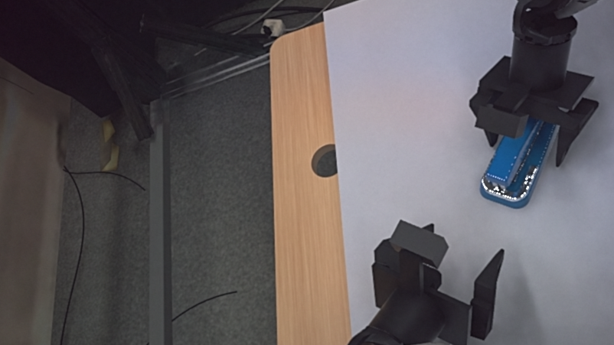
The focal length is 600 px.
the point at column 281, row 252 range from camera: 79.5 cm
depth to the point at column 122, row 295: 167.2 cm
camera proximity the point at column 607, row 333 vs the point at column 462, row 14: The point at column 607, row 333
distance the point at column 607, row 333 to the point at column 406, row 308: 22.1 cm
